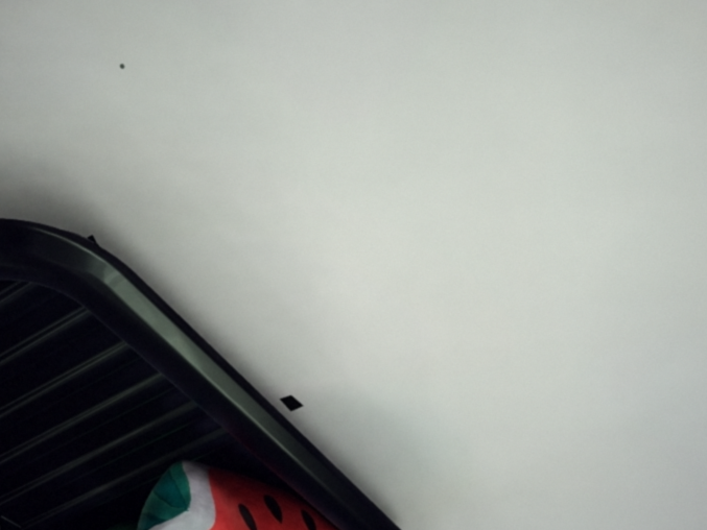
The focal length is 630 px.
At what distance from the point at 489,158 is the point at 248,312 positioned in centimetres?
8.8

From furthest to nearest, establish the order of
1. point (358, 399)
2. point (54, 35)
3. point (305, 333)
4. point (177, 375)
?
point (358, 399) → point (305, 333) → point (177, 375) → point (54, 35)

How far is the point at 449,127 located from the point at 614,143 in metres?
0.05

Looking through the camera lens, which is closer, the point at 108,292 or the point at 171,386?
the point at 108,292

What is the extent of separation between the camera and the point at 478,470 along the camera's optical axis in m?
0.26

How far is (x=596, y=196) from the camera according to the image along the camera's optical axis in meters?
0.19

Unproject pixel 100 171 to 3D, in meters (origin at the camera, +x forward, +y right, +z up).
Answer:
(0.169, -0.067, 0.025)

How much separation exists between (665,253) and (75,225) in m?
0.18

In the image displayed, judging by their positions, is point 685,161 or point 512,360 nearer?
point 685,161

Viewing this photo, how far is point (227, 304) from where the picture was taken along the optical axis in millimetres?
198

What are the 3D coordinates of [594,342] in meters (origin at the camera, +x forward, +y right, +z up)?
(0.221, 0.084, -0.027)

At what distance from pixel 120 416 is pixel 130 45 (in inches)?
5.11

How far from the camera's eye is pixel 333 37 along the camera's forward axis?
0.15 meters

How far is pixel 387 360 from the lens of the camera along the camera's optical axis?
0.717ft

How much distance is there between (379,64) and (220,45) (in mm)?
39

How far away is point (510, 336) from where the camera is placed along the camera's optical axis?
0.709ft

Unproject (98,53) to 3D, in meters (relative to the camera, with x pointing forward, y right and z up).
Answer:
(0.151, -0.061, 0.050)

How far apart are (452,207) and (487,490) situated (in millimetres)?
144

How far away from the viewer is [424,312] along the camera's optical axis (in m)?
0.21

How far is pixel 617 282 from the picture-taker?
0.674ft

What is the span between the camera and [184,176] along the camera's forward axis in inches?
6.76

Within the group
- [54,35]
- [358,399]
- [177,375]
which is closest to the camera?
[54,35]

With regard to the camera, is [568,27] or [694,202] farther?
[694,202]
